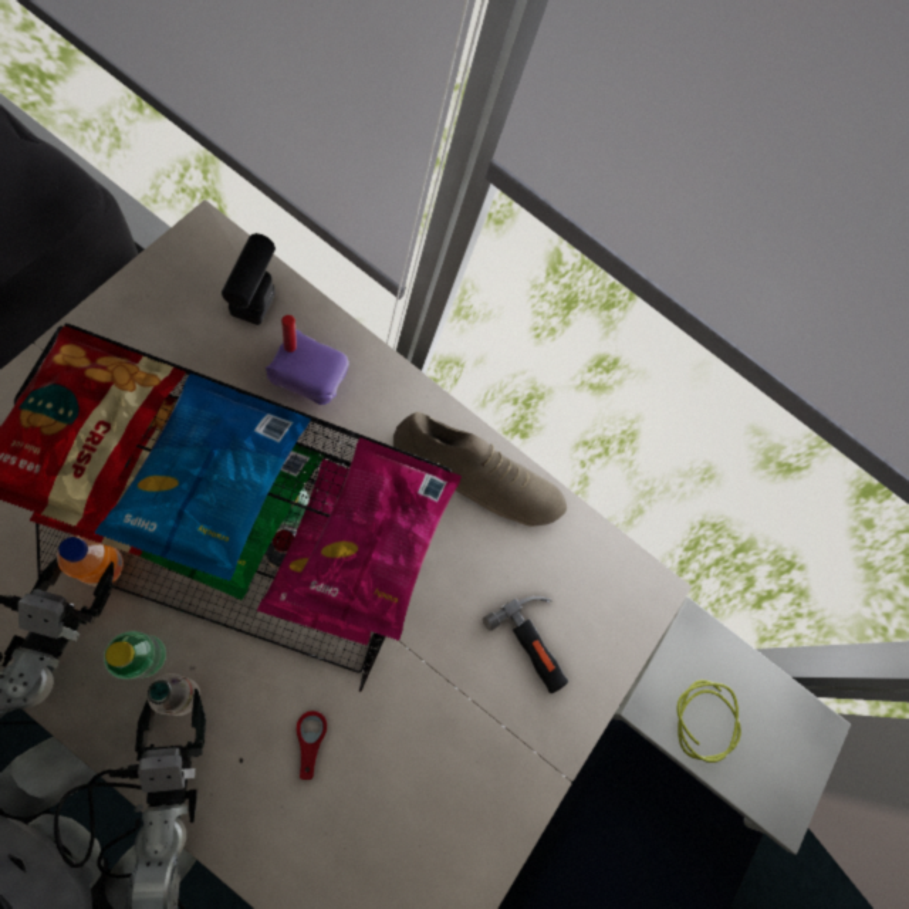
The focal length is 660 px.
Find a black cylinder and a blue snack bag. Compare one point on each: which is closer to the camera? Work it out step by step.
Black cylinder: pixel (252, 286), depth ~ 110.7 cm
Blue snack bag: pixel (225, 452), depth ~ 73.3 cm
Depths: 73.3 < 110.7
Answer: blue snack bag
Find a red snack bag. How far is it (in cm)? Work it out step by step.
Location: (41, 441)
Edge pixels: (26, 509), (123, 349)
Apparent size = sqrt((123 - 26)**2 + (509 - 349)**2) = 187 px
Real size ~ 20.7 cm
Distance from the camera = focal length * real size / apparent size = 660 * 20.7 / 187 = 73.1 cm
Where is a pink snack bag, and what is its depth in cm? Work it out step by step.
Location: (384, 523)
Edge pixels: (342, 620), (405, 454)
Apparent size = sqrt((405 - 342)**2 + (620 - 454)**2) = 178 px
Real size ~ 20.7 cm
Distance from the camera = focal length * real size / apparent size = 660 * 20.7 / 178 = 76.8 cm
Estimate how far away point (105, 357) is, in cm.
76.1
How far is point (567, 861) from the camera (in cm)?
116.4
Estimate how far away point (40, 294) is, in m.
1.44
